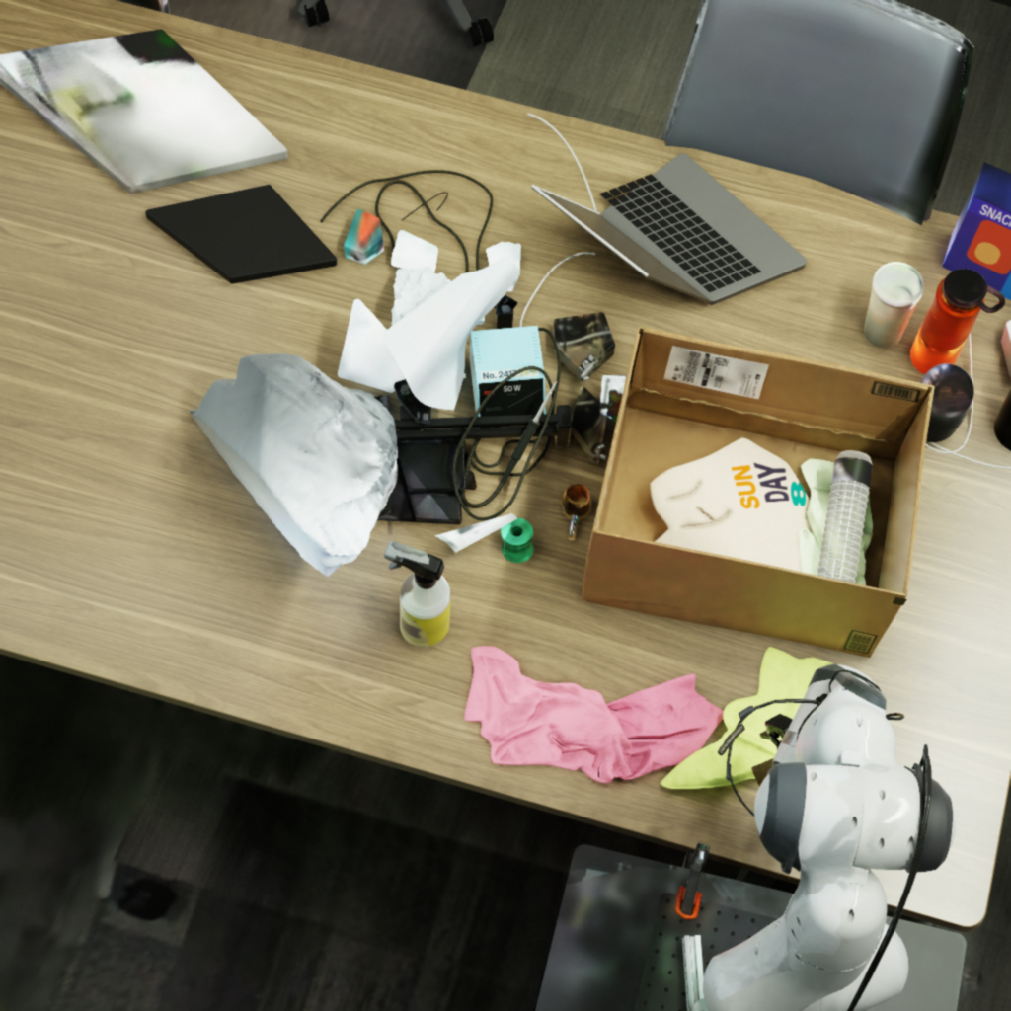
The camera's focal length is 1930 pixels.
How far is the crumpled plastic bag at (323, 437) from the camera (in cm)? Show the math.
Real size ≈ 25.2 cm
Opposite edges: (251, 495), (376, 396)
Apparent size = √((376 - 251)² + (495 - 396)²) = 159 px
Distance from the camera = focal length · real size / apparent size = 1930 · 25.2 / 159 = 305.9 cm
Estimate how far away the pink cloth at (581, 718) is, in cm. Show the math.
Real size ≈ 37.3 cm
Opposite edges: (467, 703), (709, 736)
Apparent size = √((709 - 467)² + (736 - 703)²) = 244 px
Distance from the camera = focal length · real size / apparent size = 1930 · 37.3 / 244 = 295.0 cm
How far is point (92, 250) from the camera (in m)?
3.282
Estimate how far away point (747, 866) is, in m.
2.875
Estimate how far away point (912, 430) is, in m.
2.999
